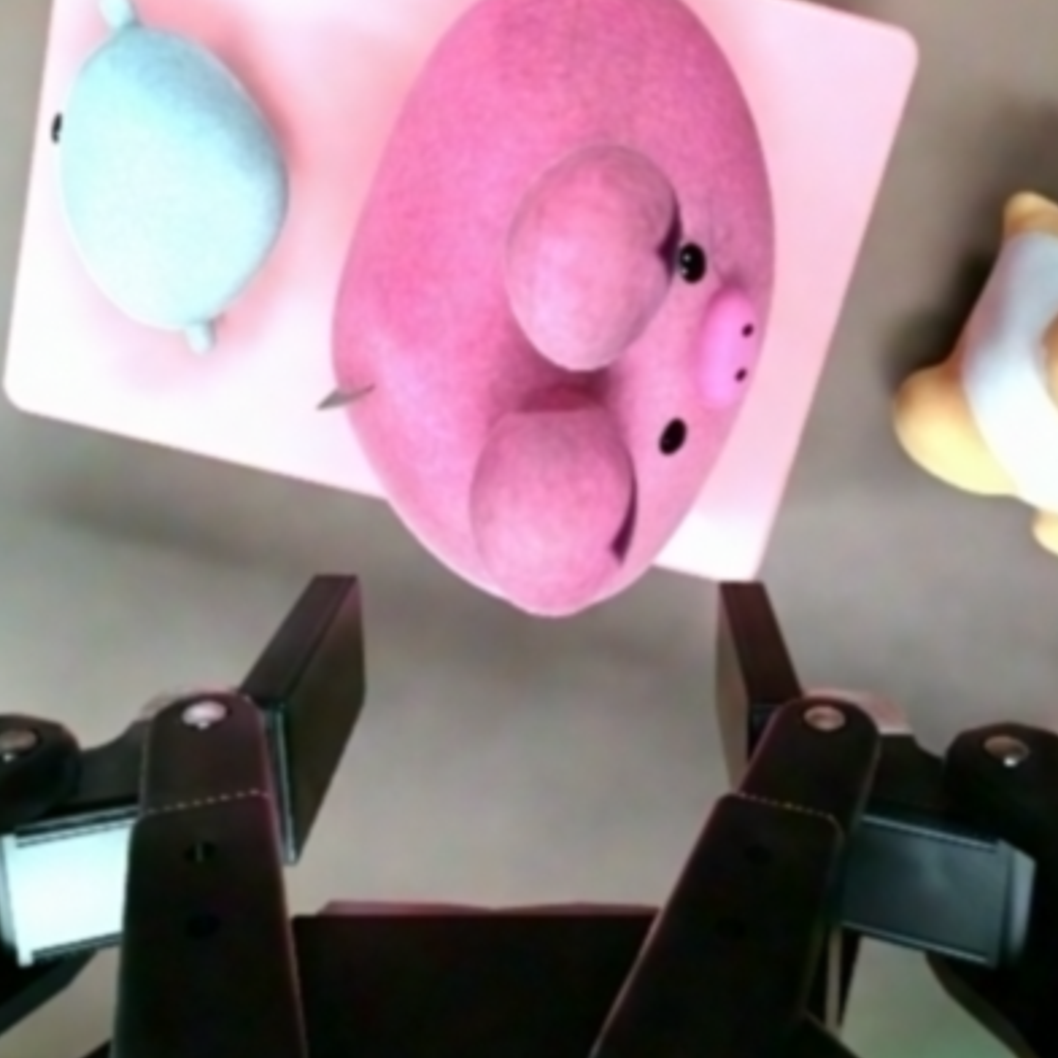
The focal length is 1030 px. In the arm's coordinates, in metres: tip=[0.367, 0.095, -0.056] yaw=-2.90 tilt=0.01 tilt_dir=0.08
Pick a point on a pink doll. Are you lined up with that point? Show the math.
Pink doll: pixel (522, 427)
Where the gripper would land: (555, 538)
Gap right in the picture ≈ -0.007 m
Gap up in the picture ≈ 0.018 m
Picture right, in the arm's axes = (cos(yaw), sin(yaw)) = (cos(-2.90), sin(-2.90)) = (-0.971, -0.239)
Picture up, in the arm's axes = (-sin(yaw), cos(yaw)) = (0.239, -0.971)
Move = gap right * picture right + gap up * picture up = -0.007 * (-0.971, -0.239) + 0.018 * (0.239, -0.971) = (0.011, -0.016) m
Goal = tip + move = (0.367, 0.095) + (0.011, -0.016) = (0.378, 0.079) m
Distance to move = sqrt(0.011^2 + (-0.016)^2) = 0.019 m
Lined up (within 0.02 m)? 0.019 < 0.02, so yes
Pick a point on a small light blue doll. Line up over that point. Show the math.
Small light blue doll: pixel (182, 225)
Where the gripper would land: (555, 538)
Gap right in the picture ≈ -0.123 m
Gap up in the picture ≈ 0.050 m
Picture right, in the arm's axes = (cos(yaw), sin(yaw)) = (cos(-2.90), sin(-2.90)) = (-0.971, -0.239)
Picture up, in the arm's axes = (-sin(yaw), cos(yaw)) = (0.239, -0.971)
Move = gap right * picture right + gap up * picture up = -0.123 * (-0.971, -0.239) + 0.050 * (0.239, -0.971) = (0.131, -0.019) m
Goal = tip + move = (0.367, 0.095) + (0.131, -0.019) = (0.498, 0.076) m
Distance to move = sqrt(0.131^2 + (-0.019)^2) = 0.132 m
Lined up already (within 0.02 m)? 0.132 >= 0.02, so no
